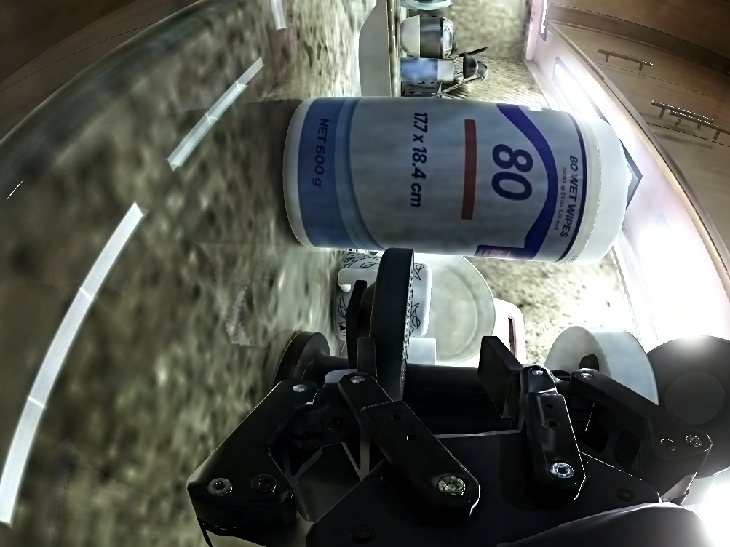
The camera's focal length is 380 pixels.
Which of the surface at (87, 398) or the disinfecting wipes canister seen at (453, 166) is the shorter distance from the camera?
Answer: surface at (87, 398)
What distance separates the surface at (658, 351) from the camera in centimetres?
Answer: 26.0
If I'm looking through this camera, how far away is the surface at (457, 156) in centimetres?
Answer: 19.3
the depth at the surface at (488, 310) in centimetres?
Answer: 57.7
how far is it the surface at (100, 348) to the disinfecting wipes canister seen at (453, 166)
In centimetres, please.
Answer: 18.1
